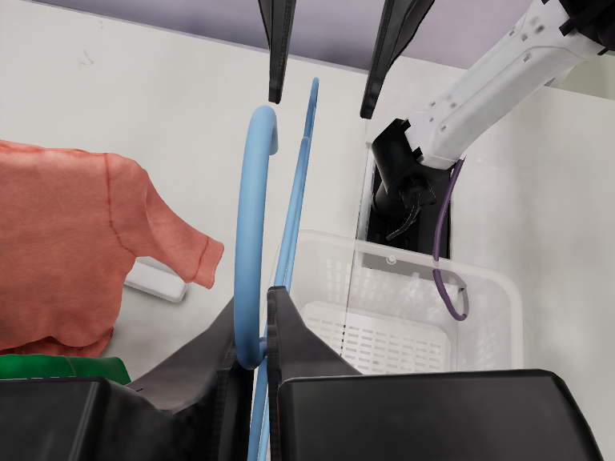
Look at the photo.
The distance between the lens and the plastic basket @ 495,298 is 55.8 cm.
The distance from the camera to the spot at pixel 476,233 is 69.5 cm.
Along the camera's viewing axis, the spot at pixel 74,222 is 34.8 cm out.
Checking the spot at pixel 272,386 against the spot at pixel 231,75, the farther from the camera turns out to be the spot at pixel 231,75.
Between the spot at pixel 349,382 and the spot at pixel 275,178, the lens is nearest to the spot at pixel 349,382.
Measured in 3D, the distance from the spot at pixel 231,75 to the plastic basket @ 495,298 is 51.6 cm.
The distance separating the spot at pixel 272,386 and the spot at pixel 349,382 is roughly 5.2 cm.
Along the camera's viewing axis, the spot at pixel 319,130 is 76.3 cm out.
